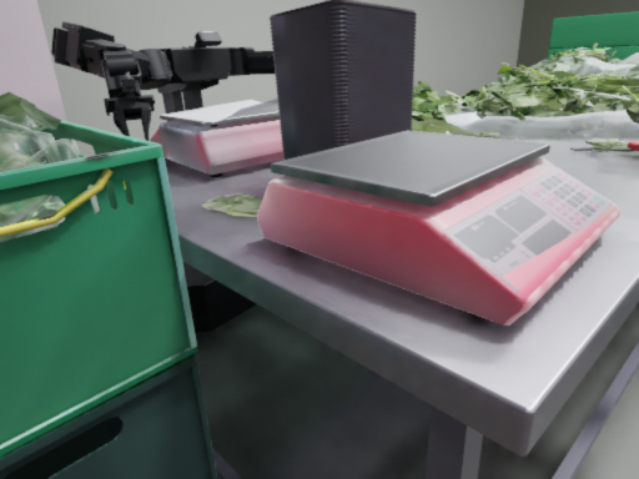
From where the camera sits, does point [306, 174] lie nearer than point [409, 20]? Answer in JSON.

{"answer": true}

Tell me the distance between the camera and point [261, 238]. I need it in meters. No need to be exact. Answer in JSON.

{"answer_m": 0.60}

Say the depth of point [417, 176]. I need it in meters. No need to be exact. Answer in JSON.

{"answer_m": 0.45}

